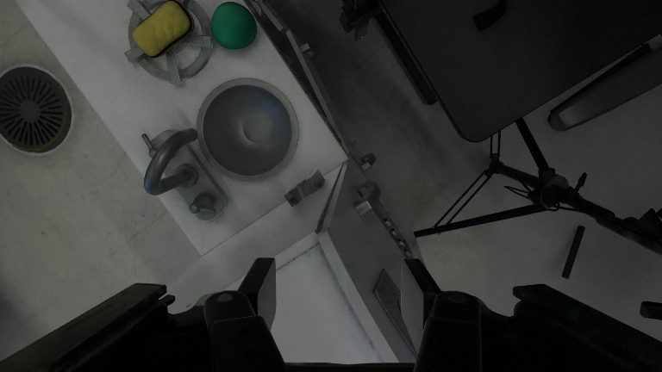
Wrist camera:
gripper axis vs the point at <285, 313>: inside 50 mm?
no

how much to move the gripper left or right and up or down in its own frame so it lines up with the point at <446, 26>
You'd move 10.6 cm to the right and 14.8 cm up.

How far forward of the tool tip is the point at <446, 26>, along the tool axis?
Roughly 26.7 cm.

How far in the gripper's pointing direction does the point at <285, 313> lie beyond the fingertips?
Roughly 15.9 cm.

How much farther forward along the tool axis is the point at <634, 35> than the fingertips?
Around 25.5 cm to go.

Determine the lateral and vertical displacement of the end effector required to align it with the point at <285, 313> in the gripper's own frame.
To center the point at <285, 313> on the tool axis, the gripper moves 3.7 cm to the left and 8.6 cm down.

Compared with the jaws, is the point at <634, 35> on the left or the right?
Right for the point at <634, 35>.

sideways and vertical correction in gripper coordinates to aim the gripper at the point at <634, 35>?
To line the gripper up with the point at <634, 35> in its own frame, it should move 27.5 cm to the right and 13.7 cm up.

